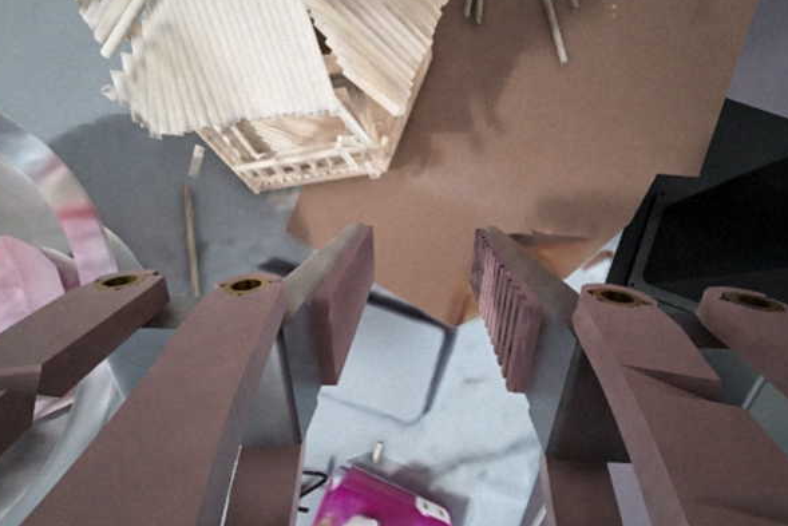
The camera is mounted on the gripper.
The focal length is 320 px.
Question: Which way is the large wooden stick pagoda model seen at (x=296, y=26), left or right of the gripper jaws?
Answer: It's left for the large wooden stick pagoda model seen at (x=296, y=26).

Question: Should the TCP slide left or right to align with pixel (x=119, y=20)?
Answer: Pretty sure it's left.

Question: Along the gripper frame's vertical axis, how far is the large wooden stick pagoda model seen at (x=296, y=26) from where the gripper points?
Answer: Shift 3.2in up to line up.

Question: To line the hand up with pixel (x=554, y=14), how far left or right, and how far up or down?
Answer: Roughly 4.3in to the right and 5.2in up.

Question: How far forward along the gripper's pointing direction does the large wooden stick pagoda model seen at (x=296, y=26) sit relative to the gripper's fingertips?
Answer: Estimated 2.9in.

